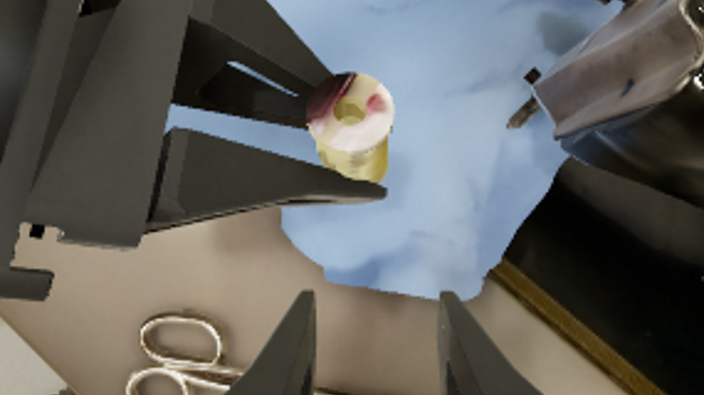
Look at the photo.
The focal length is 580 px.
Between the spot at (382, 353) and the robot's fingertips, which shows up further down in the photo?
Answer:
the spot at (382, 353)
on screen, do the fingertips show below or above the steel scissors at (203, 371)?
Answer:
above
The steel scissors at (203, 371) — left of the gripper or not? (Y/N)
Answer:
Y
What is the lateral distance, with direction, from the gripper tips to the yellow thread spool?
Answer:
left 5 mm
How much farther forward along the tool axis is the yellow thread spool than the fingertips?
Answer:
25 mm
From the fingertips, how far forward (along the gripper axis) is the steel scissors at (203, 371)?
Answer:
127 mm
